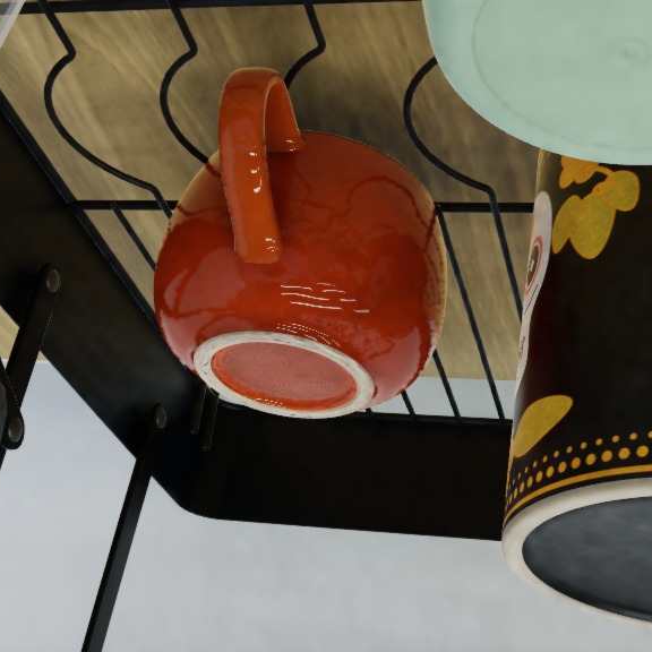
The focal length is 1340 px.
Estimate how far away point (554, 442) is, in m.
0.293
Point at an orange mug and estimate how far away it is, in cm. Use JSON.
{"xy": [271, 236], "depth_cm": 34.3}
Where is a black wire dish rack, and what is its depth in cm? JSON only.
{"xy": [93, 319], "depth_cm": 45.3}
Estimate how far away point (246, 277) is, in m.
0.349
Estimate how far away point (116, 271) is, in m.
0.465
